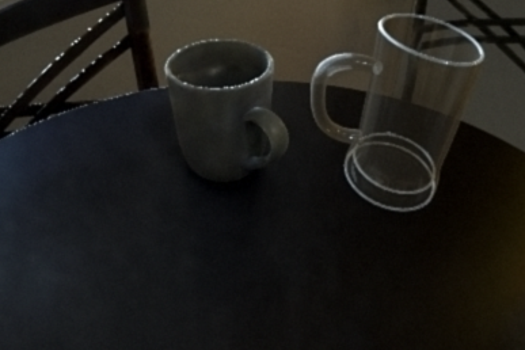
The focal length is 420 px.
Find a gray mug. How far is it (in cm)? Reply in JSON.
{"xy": [208, 101], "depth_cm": 30.6}
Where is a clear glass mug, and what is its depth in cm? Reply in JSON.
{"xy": [422, 118], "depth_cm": 27.9}
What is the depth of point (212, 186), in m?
0.39
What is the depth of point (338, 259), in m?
0.33
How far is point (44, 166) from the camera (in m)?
0.42
